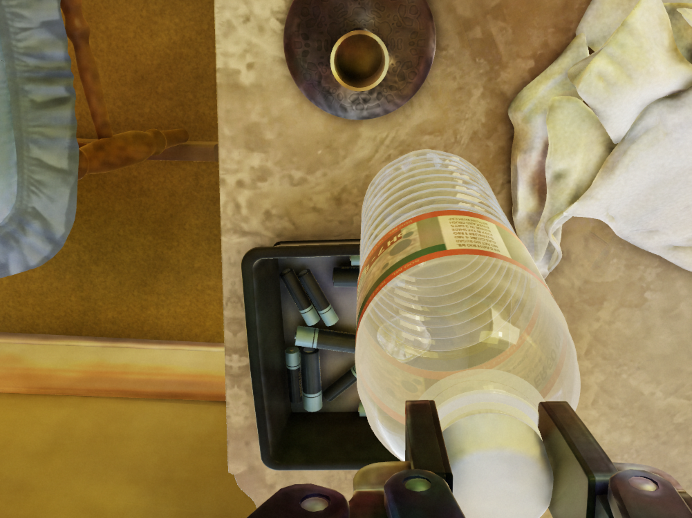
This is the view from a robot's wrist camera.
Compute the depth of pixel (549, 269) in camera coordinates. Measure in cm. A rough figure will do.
About 47cm from the camera.

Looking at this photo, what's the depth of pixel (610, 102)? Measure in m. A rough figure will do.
Around 0.37m.

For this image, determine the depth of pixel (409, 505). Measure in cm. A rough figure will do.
Around 12cm.

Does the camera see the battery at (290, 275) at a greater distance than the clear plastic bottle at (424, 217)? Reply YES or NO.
YES

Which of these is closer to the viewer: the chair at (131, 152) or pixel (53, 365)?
Should be the chair at (131, 152).

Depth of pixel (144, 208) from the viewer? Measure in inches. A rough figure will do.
It's 43in away.

